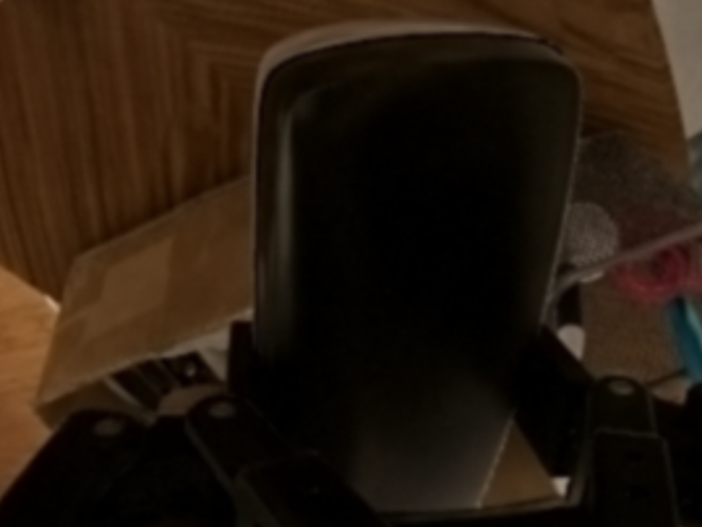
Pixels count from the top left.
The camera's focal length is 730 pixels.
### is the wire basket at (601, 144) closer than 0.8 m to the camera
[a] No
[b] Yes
[b]

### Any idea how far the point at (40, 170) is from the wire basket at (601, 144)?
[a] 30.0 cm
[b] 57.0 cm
[a]

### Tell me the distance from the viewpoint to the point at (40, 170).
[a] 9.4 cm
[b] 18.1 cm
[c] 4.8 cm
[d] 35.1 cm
[d]

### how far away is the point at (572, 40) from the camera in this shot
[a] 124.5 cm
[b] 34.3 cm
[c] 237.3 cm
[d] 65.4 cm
[b]

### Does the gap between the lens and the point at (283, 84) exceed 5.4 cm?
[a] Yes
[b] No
[a]

